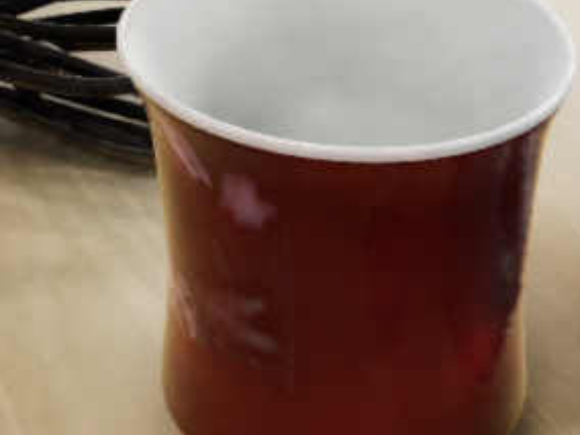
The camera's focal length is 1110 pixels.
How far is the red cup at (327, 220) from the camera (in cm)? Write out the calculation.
Real span: about 7.7 cm
Edge pixels: (159, 193), (526, 252)
Span in pixels = sqrt((526 - 159)^2 + (252 - 193)^2) = 372 px
Distance = focal length * real span / span in pixels = 1110 * 7.7 / 372 = 23.0 cm
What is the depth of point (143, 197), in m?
0.34
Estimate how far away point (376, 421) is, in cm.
23.9
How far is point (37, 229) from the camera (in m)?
0.32
